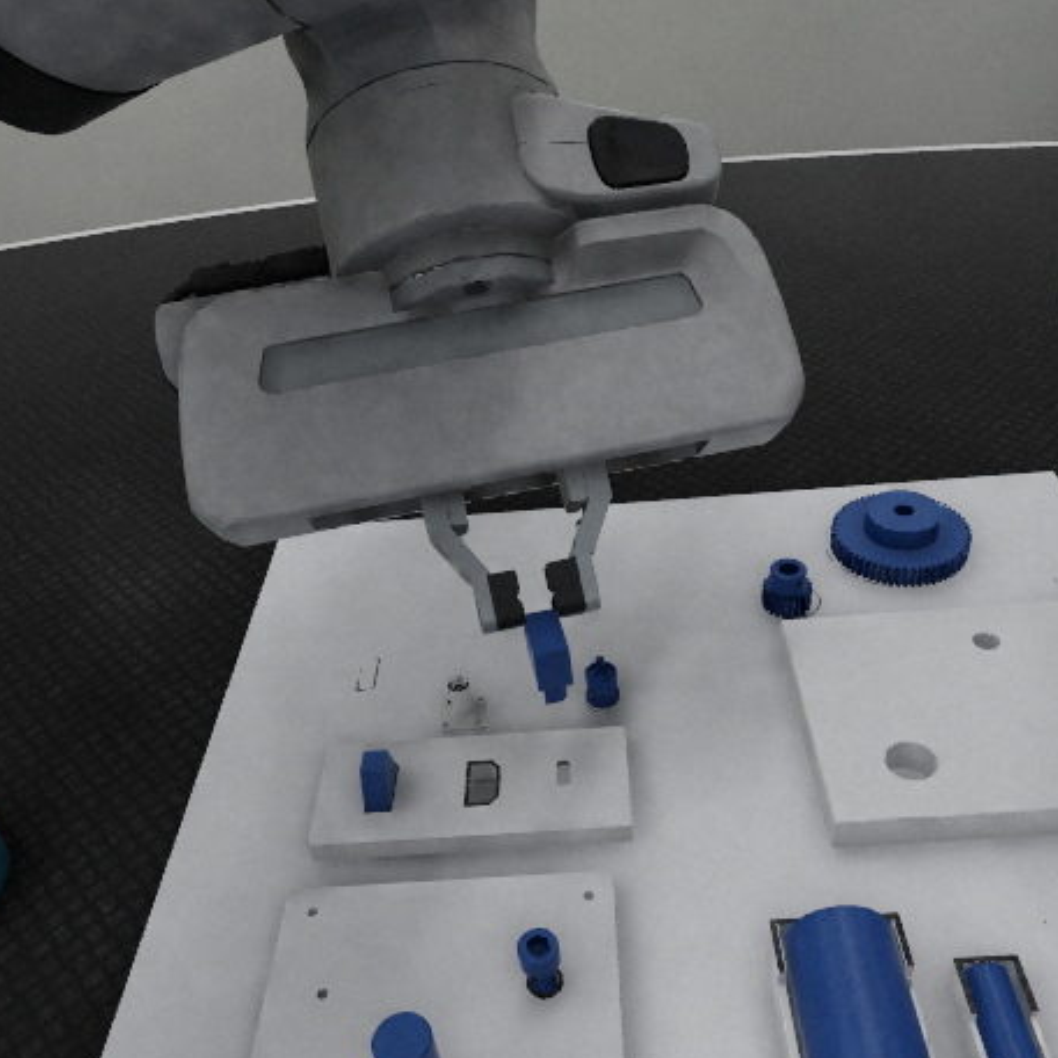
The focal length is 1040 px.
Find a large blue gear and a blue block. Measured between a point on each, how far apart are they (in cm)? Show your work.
Large blue gear: at (899, 548), depth ≈ 45.8 cm
Blue block: at (548, 643), depth ≈ 33.1 cm
Difference across the image ≈ 15.6 cm
Depth difference = 45.8 - 33.1 = 12.7 cm
Distance = √(difference across the image² + depth difference²) = √(15.6² + 12.7²) = 20.1 cm
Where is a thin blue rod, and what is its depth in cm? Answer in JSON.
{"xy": [1003, 1035], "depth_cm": 28.5}
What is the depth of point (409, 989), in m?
0.315
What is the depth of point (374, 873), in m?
0.360
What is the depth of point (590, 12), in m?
1.333
